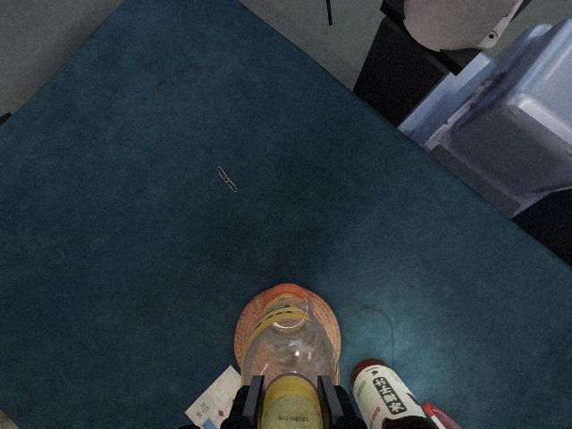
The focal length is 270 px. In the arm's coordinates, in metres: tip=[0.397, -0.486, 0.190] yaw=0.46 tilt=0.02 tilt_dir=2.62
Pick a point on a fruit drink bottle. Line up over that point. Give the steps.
Fruit drink bottle: at (287, 330)
Going straight down, the gripper lands at: (290, 309)
Gap right in the picture ≈ -0.002 m
Gap up in the picture ≈ 0.027 m (measured in the arm's xy plane; from this camera angle, the point appears below the landing spot)
Picture right, in the arm's axes = (cos(yaw), sin(yaw)) = (cos(0.46), sin(0.46)) = (0.896, 0.444)
Picture up, in the arm's axes = (-sin(yaw), cos(yaw)) = (-0.444, 0.896)
Move = gap right · picture right + gap up · picture up = -0.002 · (0.896, 0.444) + 0.027 · (-0.444, 0.896) = (-0.014, 0.023) m
Target = tip + move = (0.397, -0.486) + (-0.014, 0.023) = (0.383, -0.463) m
Distance to move = √((-0.014)² + 0.023²) = 0.027 m
Lined up before the move (within 0.02 m)? 0.027 ≥ 0.02, so no
